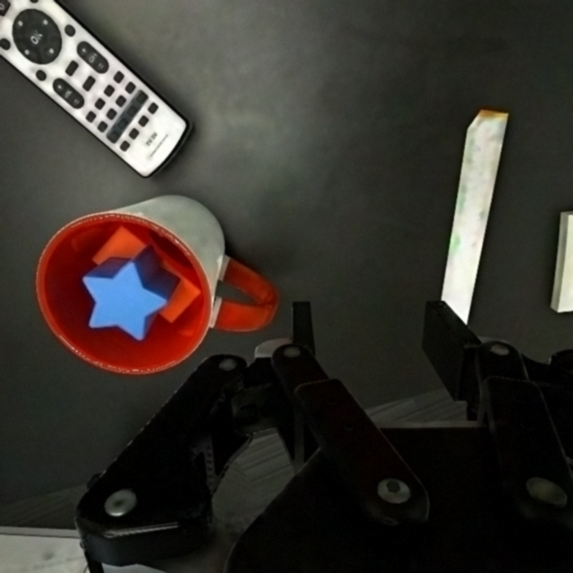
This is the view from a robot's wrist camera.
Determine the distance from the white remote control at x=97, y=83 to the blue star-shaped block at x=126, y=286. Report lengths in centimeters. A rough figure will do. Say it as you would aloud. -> fourteen centimetres
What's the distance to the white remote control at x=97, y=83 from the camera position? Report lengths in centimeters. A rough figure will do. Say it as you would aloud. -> twenty-seven centimetres
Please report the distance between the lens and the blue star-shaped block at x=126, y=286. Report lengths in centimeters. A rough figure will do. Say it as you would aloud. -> twenty-two centimetres
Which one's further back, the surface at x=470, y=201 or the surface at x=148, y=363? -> the surface at x=470, y=201
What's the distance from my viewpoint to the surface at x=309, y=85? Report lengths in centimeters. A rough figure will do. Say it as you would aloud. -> twenty-nine centimetres
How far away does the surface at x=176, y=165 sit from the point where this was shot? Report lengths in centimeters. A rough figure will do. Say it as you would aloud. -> thirty centimetres
